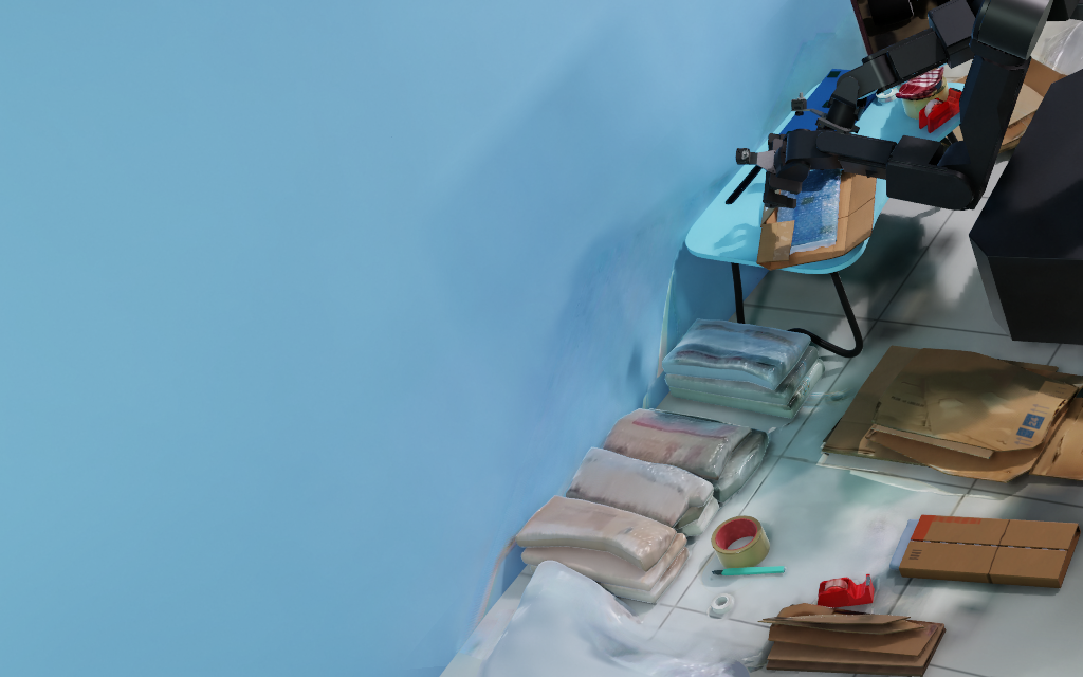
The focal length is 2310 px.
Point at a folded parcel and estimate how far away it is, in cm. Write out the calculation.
Location: (929, 555)
Opposite edges: (897, 545), (1072, 555)
Span in the image = √((1072 - 897)² + (555 - 545)²) = 175 px
Actual span ≈ 31.3 cm
Depth = focal length × actual span / span in the image = 2310 × 31.3 / 175 = 413.2 cm
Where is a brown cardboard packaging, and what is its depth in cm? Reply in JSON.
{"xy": [772, 240], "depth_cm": 452.4}
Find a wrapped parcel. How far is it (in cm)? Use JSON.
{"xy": [665, 507], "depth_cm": 432.1}
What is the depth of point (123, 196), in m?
3.604
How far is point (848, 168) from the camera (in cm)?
436.6
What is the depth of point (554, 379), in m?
4.454
